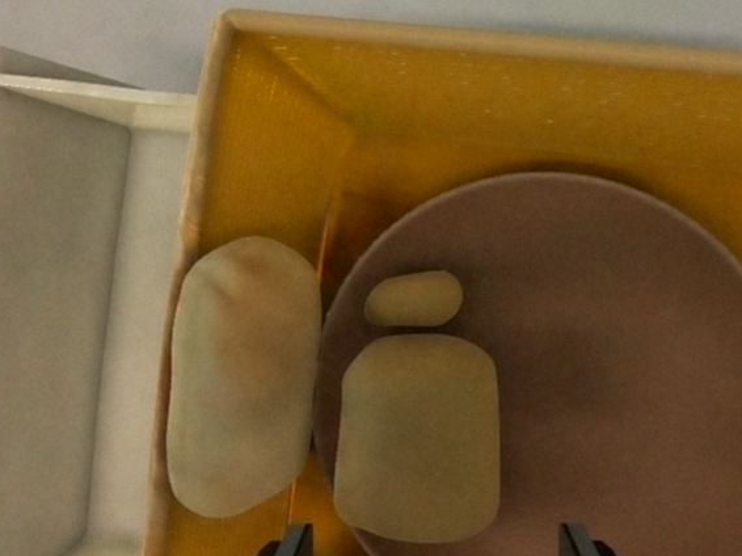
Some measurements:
Say the move that gets the fingers lined up with the small bread roll.
Answer:
1.7 cm to the left, 7.2 cm up
Say the move that gets the fingers lined up with the pale bread loaf near (224, 365).
Answer:
8.0 cm to the left, 4.9 cm up
Say the move that gets the fingers lined up with pixel (130, 159).
Answer:
24.0 cm to the left, 14.8 cm up
Say the move that gets the fingers lined up with pixel (594, 434).
Answer:
7.1 cm to the right, 0.8 cm up
Distance the end effector must still advance to draw even with the pale bread loaf near (224, 365)?
Answer:
3.7 cm
How far ahead of the fingertips, along the approach axis, is the small bread roll?
Answer:
6.1 cm
